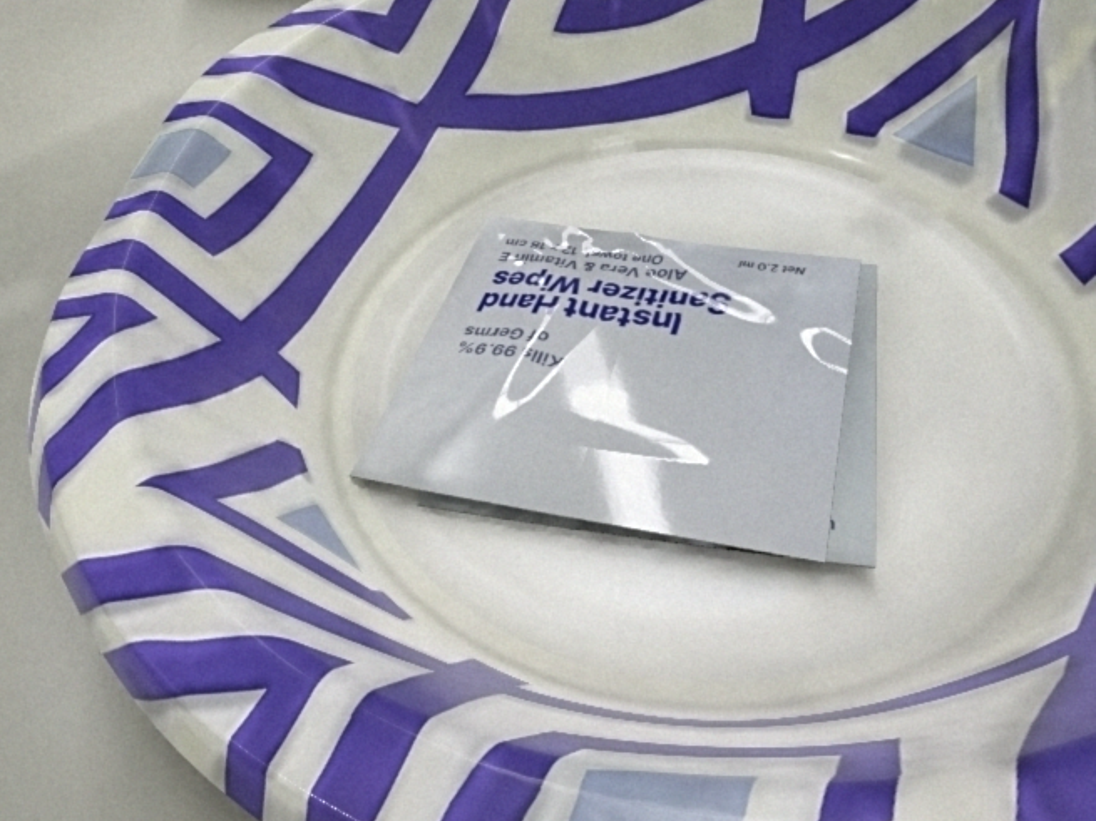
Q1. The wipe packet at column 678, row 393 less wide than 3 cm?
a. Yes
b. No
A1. b

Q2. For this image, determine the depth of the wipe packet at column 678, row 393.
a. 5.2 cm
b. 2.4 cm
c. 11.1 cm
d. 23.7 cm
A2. c

